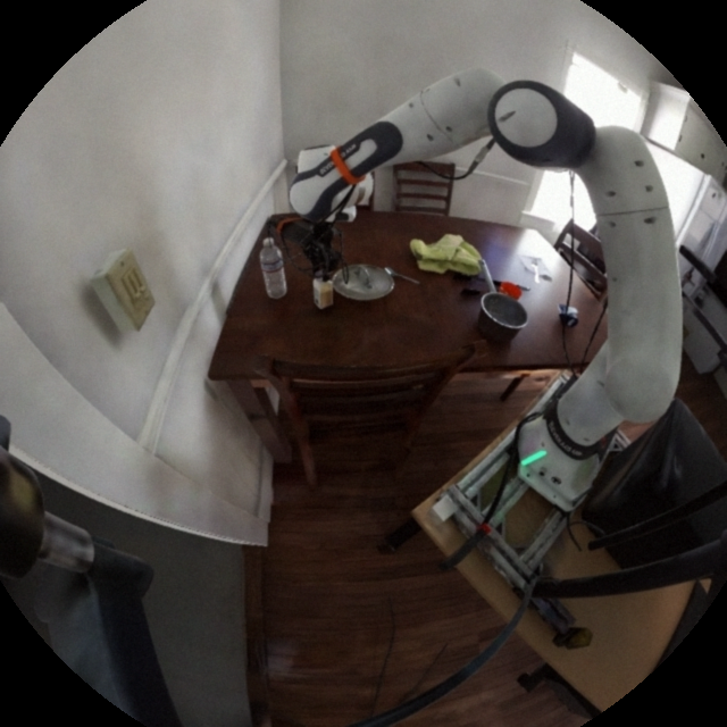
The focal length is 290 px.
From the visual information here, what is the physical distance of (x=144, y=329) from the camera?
432 millimetres

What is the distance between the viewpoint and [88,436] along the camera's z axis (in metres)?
0.263

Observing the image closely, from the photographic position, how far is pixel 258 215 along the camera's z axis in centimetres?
110.4

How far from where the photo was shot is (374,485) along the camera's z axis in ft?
4.137

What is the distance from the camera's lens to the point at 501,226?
1361mm

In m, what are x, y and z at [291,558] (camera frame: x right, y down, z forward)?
(-0.309, 0.834, 1.030)

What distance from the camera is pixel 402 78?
43.84 inches

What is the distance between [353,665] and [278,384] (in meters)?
1.209

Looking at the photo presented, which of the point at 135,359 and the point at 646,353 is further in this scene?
the point at 135,359

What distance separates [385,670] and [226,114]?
2.125 metres

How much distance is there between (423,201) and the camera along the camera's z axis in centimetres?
180.6

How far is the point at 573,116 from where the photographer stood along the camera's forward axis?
156 mm

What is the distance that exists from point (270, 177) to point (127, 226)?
44.76 inches

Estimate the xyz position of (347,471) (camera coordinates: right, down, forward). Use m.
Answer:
(-0.077, 0.507, 1.297)

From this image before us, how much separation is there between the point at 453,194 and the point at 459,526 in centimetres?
202.6

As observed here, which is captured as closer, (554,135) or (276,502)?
(554,135)
